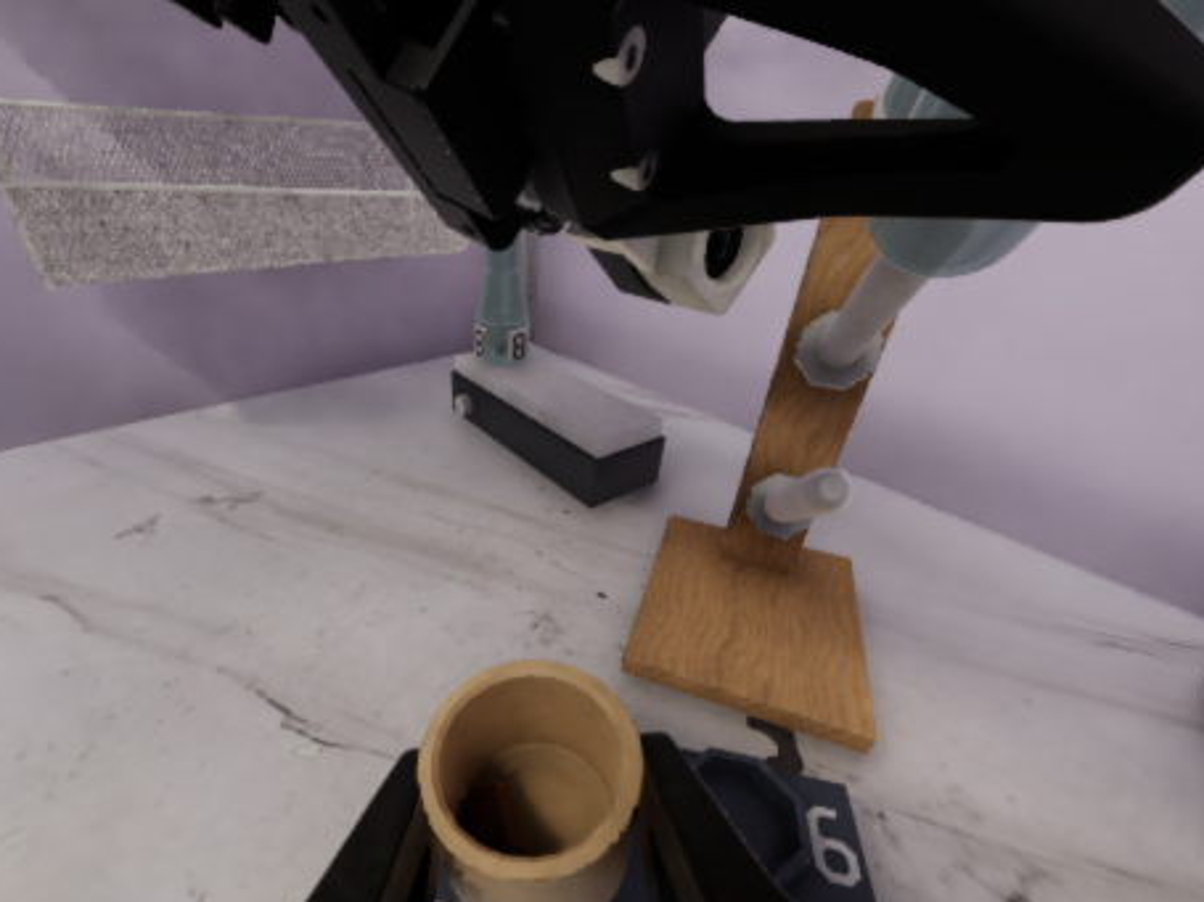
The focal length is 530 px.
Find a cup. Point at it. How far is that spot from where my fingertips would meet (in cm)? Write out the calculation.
Where the fingertips would meet: pixel (532, 771), depth ≈ 9.6 cm
Cup: pixel (572, 816), depth ≈ 10.4 cm
Ahead = object depth − fingertip depth = 10.4 − 9.6 = 0.8 cm
Right of the fingertips ≈ 0.8 cm
Down from the fingertips ≈ 1.3 cm
Straight-line distance = √(ahead² + right² + down²) = √(0.8² + 0.8² + 1.3²) = 1.7 cm
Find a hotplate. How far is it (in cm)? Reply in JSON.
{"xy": [586, 443], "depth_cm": 35.9}
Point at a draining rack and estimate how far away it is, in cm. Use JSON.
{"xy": [779, 659], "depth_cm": 25.4}
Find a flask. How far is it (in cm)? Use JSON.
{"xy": [512, 326], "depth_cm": 43.1}
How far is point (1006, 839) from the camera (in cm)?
20.4
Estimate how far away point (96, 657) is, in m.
0.259
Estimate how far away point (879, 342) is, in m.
0.216
